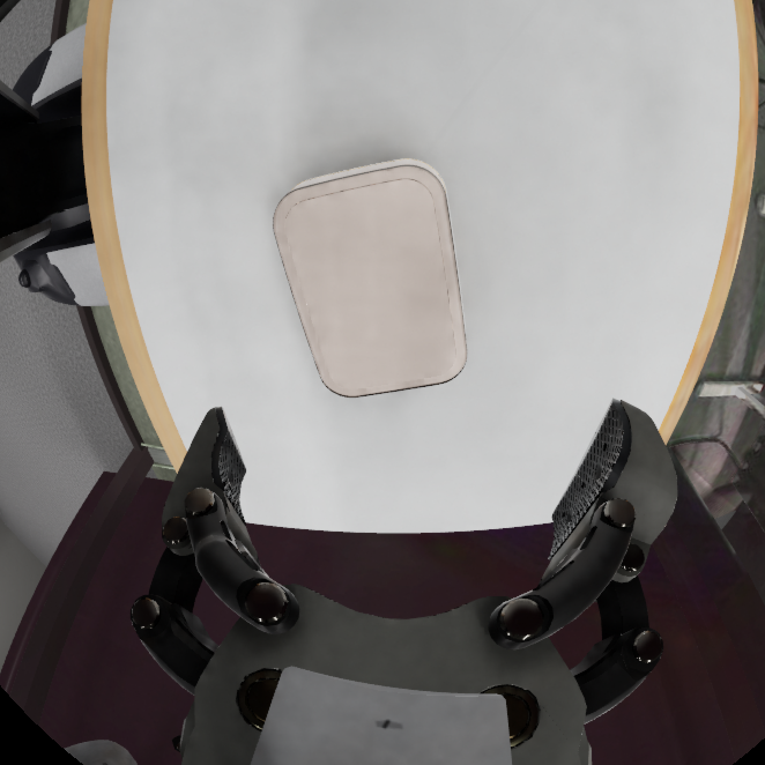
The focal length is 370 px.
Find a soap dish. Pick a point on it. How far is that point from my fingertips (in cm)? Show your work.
Where the fingertips would meet: pixel (411, 401), depth ≈ 12.9 cm
Soap dish: pixel (357, 250), depth ≈ 17.8 cm
Ahead = object depth - fingertip depth = 17.8 - 12.9 = 4.9 cm
Right of the fingertips ≈ -2.6 cm
Down from the fingertips ≈ -6.6 cm
Total distance = sqrt(ahead^2 + right^2 + down^2) = sqrt(4.9^2 + (-2.6)^2 + (-6.6)^2) = 8.6 cm
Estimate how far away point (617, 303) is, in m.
0.255
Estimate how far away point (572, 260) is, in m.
0.239
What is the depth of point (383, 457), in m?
0.322
